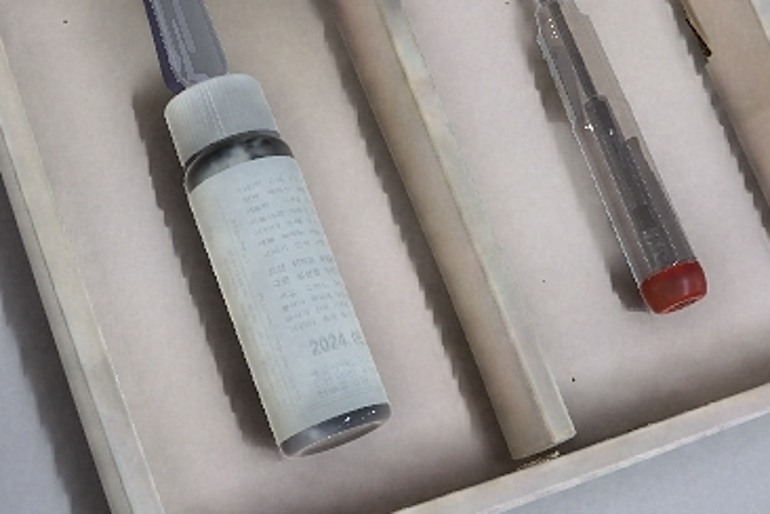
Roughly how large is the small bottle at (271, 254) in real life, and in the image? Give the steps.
Real size: about 6.6 cm
Edge pixels: (229, 139), (341, 446)
Size in pixels = sqrt((341 - 229)^2 + (446 - 139)^2) = 327 px
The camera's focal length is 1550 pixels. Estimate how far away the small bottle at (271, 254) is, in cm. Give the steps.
Distance = focal length * real size / size in pixels = 1550 * 6.6 / 327 = 31.3 cm
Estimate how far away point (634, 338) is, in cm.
35.3
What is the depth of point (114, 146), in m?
0.33
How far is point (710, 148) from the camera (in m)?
0.38
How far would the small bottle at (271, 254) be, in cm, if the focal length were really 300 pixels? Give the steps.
Distance = focal length * real size / size in pixels = 300 * 6.6 / 327 = 6.1 cm
